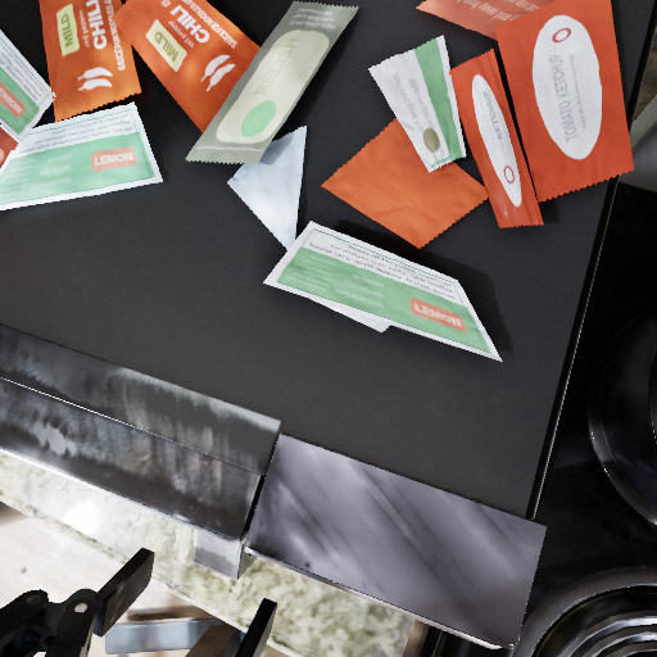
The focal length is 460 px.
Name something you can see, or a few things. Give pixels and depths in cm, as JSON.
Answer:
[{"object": "sachet", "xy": [560, 116], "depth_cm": 16.9}]

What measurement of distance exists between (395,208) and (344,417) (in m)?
0.083

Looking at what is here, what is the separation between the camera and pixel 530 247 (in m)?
0.170

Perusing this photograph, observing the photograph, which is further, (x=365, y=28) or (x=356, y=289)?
(x=365, y=28)

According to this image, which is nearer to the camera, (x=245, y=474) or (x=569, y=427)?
(x=245, y=474)

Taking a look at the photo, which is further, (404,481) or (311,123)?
(311,123)

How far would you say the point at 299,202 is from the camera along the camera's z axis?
0.610 ft

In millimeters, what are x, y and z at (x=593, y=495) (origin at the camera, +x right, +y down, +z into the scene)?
(212, 134, 365)

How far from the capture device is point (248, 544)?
16.9cm

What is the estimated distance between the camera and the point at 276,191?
18.4 centimetres

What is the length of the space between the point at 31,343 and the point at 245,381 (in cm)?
9.6

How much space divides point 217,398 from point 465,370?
95 millimetres

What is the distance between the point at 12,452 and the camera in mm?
189

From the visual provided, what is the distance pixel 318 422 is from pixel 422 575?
0.063 m

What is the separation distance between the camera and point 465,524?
15.9cm

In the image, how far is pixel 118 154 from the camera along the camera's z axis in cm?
19.8

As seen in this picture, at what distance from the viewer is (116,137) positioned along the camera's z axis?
199 millimetres

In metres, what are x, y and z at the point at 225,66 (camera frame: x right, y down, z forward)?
(-0.044, -0.112, 0.195)
